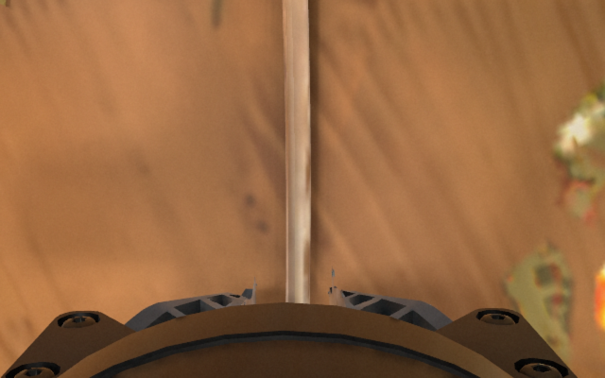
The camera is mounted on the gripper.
At what distance from the camera does the wooden skewer near (299, 214) appear in centimeters?
about 16.9 cm

Is distance camera to the surface at (235, 91) smaller than 40 cm?
yes

How much distance separates the camera from the surface at (347, 188) in centimeters?
about 17.9 cm

Distance of the surface at (211, 138) from the lens in centimeters?
about 17.7 cm

Depth estimate for the surface at (146, 303), please. Use centimeters.
about 18.4 cm

For this image, determine the depth of the surface at (336, 77). Use centimeters.
about 17.4 cm

How far into the scene is the surface at (552, 16), counting from the camera in centimeters?
about 17.2 cm

From this vantage point, how far off is the surface at (55, 155) in centimeters?
about 17.8 cm

